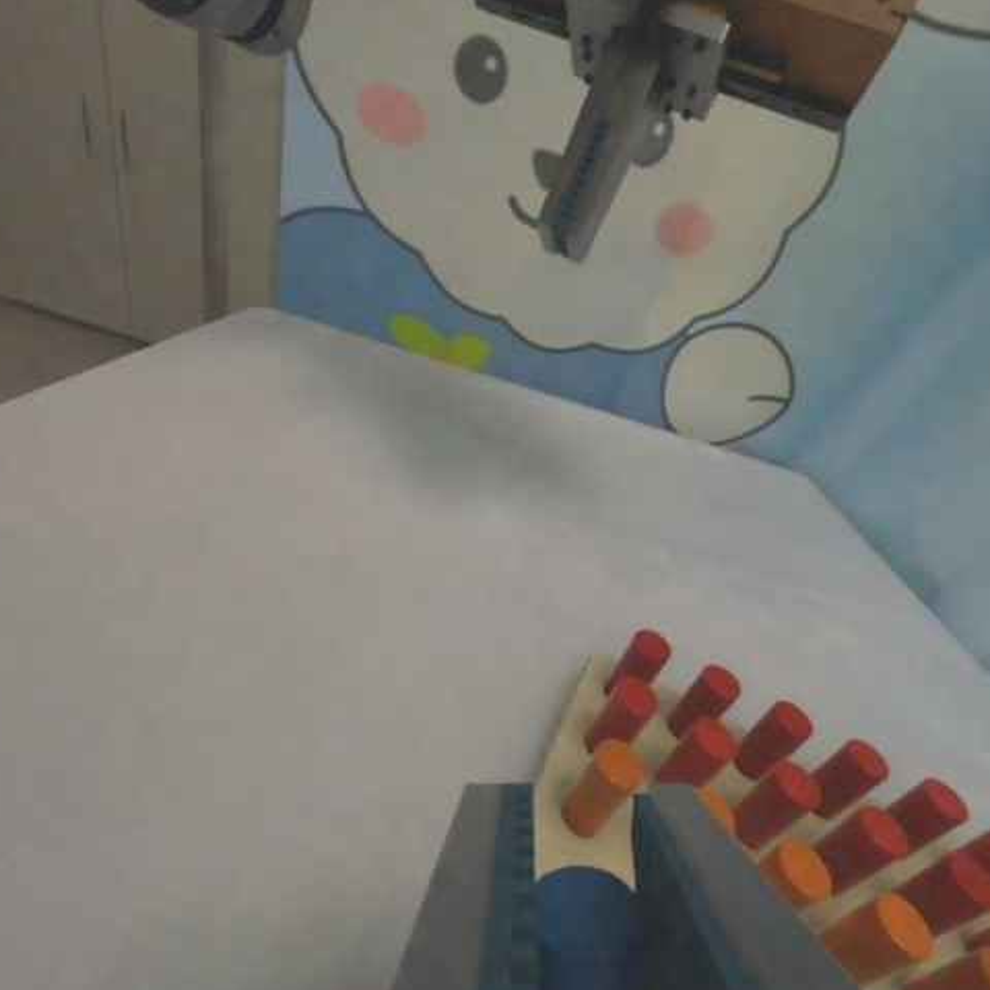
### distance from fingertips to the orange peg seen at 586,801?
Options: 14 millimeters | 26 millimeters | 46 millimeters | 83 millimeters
83 millimeters

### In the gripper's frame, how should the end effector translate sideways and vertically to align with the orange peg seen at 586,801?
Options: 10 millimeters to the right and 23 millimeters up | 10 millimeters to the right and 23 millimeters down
10 millimeters to the right and 23 millimeters down

